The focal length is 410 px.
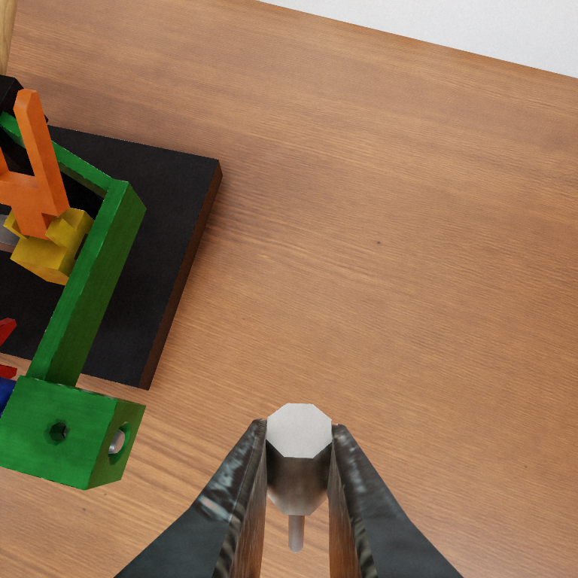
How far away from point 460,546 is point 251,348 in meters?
0.17

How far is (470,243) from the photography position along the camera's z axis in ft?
1.01

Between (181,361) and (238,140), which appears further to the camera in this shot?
(238,140)

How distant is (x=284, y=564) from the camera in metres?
0.24

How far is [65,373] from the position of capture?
154 millimetres

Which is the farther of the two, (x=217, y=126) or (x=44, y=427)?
(x=217, y=126)

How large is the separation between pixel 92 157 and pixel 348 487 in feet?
1.03

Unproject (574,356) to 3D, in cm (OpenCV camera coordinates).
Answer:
(19.3, 4.6, 27.8)

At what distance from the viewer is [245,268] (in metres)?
0.30

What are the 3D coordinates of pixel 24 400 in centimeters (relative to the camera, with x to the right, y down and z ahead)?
(-8.8, 3.7, 13.7)

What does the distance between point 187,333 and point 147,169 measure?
0.12m

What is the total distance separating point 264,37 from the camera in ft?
1.23

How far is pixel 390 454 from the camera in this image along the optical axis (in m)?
0.26

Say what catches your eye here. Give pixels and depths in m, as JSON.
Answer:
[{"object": "pin", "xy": [296, 480], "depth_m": 0.086}]

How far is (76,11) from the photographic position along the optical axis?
38.9 centimetres

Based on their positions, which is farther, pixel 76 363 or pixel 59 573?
pixel 59 573

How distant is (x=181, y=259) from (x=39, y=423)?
15.8cm

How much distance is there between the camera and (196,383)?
0.28 metres
